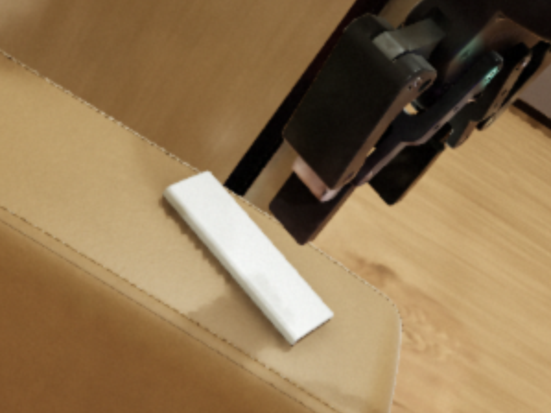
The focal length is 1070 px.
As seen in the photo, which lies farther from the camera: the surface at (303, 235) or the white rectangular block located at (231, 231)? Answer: the white rectangular block located at (231, 231)
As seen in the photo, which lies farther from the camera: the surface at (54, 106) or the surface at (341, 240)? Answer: the surface at (341, 240)
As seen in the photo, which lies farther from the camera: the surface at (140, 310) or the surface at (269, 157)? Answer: the surface at (269, 157)
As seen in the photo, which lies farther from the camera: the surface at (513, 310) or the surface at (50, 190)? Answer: the surface at (513, 310)
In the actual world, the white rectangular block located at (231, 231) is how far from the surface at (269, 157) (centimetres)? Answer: 57.5 centimetres
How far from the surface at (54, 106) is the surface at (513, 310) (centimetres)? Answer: 147.1 centimetres
